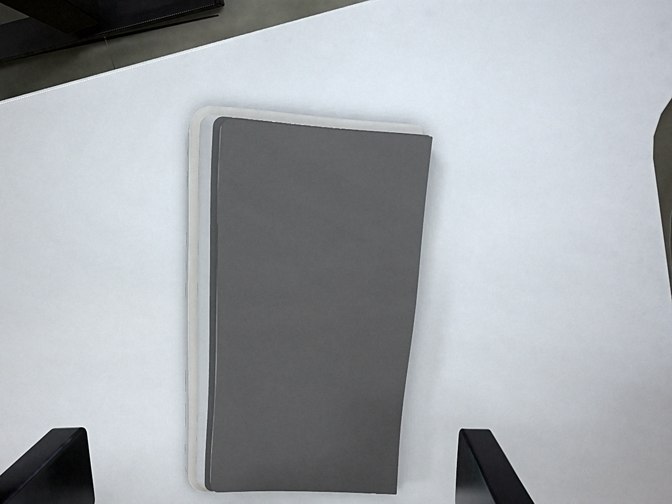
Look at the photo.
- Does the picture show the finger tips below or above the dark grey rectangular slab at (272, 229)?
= Below.
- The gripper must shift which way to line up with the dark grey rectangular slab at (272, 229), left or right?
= left
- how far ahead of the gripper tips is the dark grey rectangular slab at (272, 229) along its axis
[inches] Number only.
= 3
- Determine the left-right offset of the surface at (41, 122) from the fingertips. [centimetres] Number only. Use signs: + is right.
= -11
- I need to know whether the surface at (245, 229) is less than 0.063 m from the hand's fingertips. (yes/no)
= No.
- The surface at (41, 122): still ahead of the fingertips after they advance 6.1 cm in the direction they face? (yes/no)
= Yes.
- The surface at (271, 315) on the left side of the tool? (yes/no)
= Yes.
